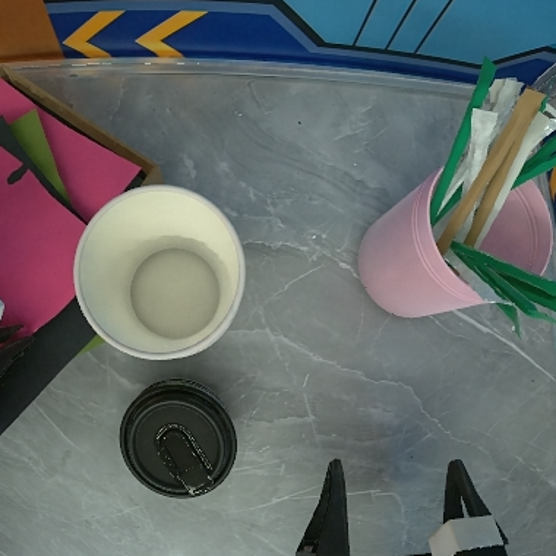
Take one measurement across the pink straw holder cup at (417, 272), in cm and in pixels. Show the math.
Actual size ≈ 9.5 cm
Edges: (396, 203), (431, 314)
Size in pixels = √((431 - 396)² + (314 - 203)²) = 116 px
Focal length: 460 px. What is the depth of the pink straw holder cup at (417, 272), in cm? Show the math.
Depth = focal length × actual size / size in pixels = 460 × 9.5 / 116 = 37.7 cm
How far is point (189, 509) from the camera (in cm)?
33.4
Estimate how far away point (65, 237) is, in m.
0.302
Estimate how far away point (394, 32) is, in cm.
46.2
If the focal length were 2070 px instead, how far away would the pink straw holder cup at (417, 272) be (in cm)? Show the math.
Depth = focal length × actual size / size in pixels = 2070 × 9.5 / 116 = 169.5 cm
